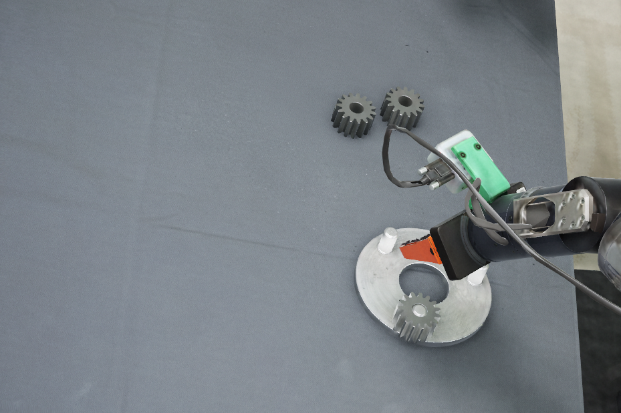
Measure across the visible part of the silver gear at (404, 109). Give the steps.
Real size: about 4.2 cm
Edges: (383, 101), (420, 115)
Apparent size = sqrt((420 - 383)^2 + (115 - 101)^2) = 40 px
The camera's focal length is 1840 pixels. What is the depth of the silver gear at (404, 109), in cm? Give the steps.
Distance from the camera = focal length * real size / apparent size = 1840 * 4.2 / 40 = 193.2 cm
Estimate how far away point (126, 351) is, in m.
1.659
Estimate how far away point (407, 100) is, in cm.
192.5
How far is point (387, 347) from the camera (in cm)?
173.4
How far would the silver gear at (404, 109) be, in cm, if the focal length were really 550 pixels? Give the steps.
Distance from the camera = focal length * real size / apparent size = 550 * 4.2 / 40 = 57.8 cm
